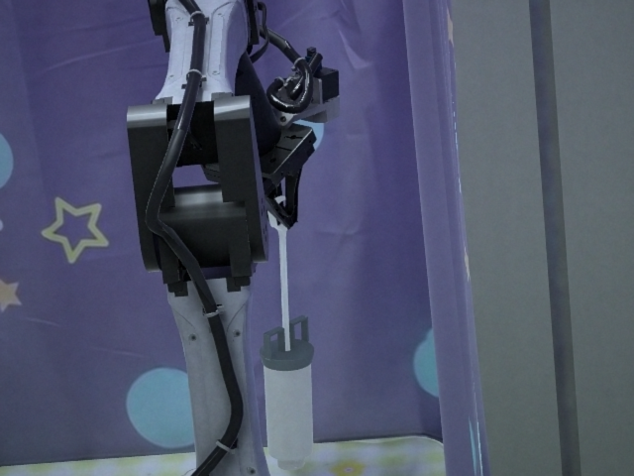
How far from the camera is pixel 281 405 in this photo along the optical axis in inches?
70.22

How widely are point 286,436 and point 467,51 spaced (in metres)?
1.193

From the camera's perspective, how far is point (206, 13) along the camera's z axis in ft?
4.938

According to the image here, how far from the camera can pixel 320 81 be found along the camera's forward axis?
5.614ft

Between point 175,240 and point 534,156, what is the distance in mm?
1613

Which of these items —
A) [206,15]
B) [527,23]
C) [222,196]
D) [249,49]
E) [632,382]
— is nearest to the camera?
[222,196]

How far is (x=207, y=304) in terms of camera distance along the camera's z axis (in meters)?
1.386

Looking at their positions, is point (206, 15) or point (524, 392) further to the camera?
point (524, 392)

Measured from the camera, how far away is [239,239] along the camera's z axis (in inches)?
54.61

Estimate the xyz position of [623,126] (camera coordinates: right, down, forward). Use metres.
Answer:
(0.469, -0.170, 2.899)

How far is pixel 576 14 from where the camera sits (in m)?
2.842

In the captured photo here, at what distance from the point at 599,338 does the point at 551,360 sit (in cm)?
8.4

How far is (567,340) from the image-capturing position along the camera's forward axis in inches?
83.46

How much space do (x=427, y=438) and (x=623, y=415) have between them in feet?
3.889

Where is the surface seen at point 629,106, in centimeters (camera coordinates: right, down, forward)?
(47.6, -20.0, 288.8)

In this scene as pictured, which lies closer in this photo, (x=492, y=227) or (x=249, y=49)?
(x=249, y=49)

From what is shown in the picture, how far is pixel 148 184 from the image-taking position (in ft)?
4.539
